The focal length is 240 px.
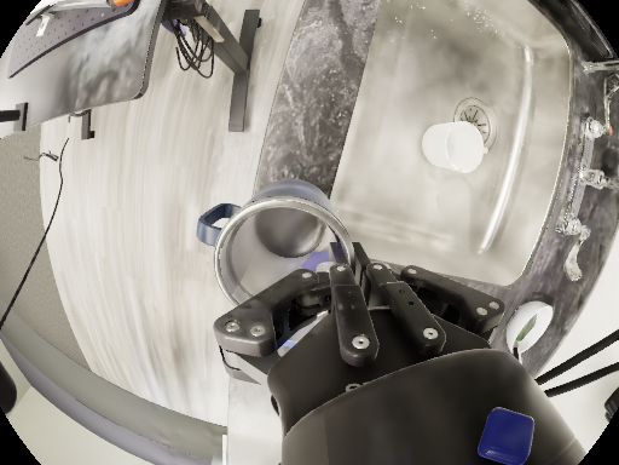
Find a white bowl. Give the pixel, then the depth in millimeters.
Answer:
(524, 317), 301 millimeters

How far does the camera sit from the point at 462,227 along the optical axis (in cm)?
43.8

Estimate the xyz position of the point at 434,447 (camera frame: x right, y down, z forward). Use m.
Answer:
(0.018, 0.032, 0.023)

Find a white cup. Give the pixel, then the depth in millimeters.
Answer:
(452, 149), 378 millimeters

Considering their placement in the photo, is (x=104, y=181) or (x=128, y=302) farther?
(x=128, y=302)

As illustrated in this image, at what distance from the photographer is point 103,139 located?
1004 millimetres

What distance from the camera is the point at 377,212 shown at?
1.397 ft

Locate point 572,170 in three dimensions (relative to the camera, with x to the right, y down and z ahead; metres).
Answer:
(0.484, -0.115, 0.250)

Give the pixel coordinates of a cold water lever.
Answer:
(570, 267)

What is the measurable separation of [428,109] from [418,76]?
62 mm

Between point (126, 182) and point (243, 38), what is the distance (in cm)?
98.6

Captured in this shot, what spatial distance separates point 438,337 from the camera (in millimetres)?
69

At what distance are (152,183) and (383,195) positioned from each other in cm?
121.2

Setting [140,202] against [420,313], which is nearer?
[420,313]

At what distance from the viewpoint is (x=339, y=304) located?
89mm

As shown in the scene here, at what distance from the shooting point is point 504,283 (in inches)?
13.81

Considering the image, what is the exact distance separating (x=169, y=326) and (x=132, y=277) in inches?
16.91

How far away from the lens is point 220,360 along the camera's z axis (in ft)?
5.09

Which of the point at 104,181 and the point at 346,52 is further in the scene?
the point at 104,181

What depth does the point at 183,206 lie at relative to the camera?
1.16 meters
